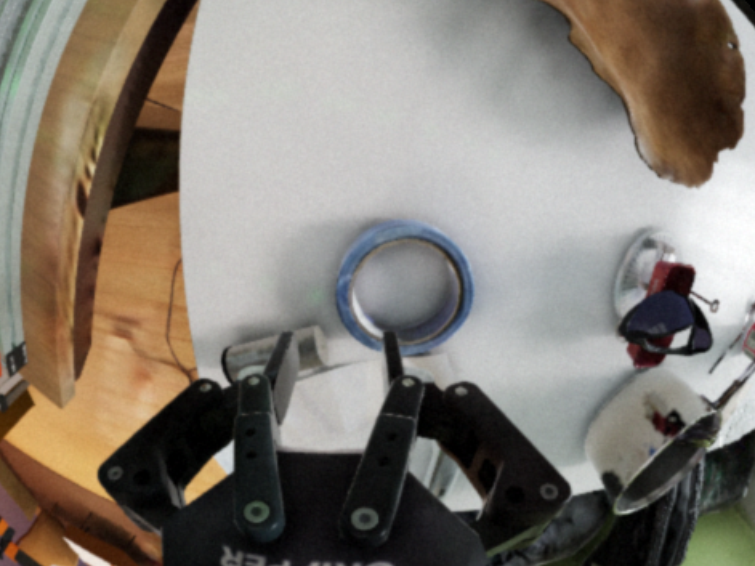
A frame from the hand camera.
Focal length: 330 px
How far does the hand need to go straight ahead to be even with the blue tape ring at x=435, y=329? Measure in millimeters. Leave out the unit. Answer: 70
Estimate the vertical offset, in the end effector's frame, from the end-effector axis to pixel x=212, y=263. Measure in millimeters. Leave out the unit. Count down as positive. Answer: -13
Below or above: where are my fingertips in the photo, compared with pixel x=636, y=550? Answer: Above
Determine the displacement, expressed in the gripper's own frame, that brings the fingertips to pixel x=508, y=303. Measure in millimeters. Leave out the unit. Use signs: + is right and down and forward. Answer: (131, 21, 91)
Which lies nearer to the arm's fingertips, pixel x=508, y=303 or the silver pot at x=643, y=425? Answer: pixel x=508, y=303
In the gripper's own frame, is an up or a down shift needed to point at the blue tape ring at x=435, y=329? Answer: down
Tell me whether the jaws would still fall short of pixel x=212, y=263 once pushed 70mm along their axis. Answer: Yes
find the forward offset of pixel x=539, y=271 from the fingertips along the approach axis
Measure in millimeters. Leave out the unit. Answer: 91
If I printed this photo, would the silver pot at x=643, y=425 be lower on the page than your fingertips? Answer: Yes
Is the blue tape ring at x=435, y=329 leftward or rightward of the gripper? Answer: right
